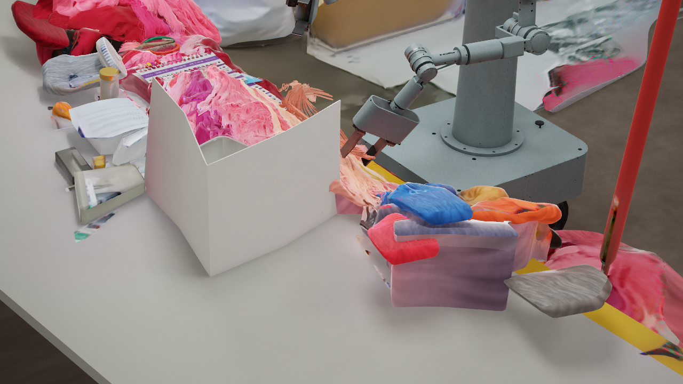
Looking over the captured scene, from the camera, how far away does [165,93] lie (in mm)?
4662

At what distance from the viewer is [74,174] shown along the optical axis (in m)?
4.87

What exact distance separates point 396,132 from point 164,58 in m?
0.86

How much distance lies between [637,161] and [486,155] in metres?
0.92

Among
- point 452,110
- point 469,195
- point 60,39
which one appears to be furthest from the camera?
point 452,110

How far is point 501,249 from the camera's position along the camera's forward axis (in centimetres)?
434.1

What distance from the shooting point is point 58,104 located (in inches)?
204.67

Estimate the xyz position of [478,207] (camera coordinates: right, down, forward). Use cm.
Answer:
(32.9, 3.6, 451.3)

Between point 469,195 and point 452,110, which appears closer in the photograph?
point 469,195

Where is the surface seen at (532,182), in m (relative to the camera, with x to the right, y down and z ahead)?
(0.557, -0.027, 5.485)

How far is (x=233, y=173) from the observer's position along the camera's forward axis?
441.8 cm

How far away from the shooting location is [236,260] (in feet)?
14.93

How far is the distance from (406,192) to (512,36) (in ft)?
1.96

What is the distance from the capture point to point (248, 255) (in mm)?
4574

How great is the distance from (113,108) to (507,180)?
3.806ft

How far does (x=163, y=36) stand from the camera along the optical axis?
5535mm

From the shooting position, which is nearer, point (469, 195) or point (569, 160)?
point (469, 195)

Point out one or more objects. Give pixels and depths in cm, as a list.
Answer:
- printed white sheet (114, 118): 503.6 cm
- large orange thread skein (294, 95): 513.9 cm
- red rod (610, 242): 479.7 cm
